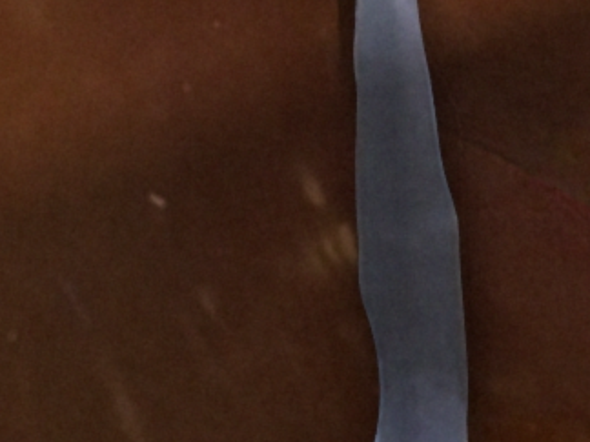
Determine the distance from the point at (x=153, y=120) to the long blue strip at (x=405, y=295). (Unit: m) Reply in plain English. The distance of the point at (x=153, y=120) from the long blue strip at (x=405, y=295) is about 0.065 m.
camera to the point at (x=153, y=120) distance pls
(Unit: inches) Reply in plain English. Relative to the camera, the point at (x=153, y=120) sits at a depth of 8.2 in.
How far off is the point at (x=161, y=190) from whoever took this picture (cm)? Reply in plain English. Looking through the camera, the point at (x=161, y=190) is about 20.4 cm away.
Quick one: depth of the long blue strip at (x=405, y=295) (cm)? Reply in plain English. In this image, the depth of the long blue strip at (x=405, y=295) is roughly 18.8 cm.
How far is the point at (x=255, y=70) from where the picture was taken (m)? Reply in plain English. The point at (x=255, y=70) is at a depth of 0.206 m.
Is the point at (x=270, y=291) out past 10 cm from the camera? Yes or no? yes
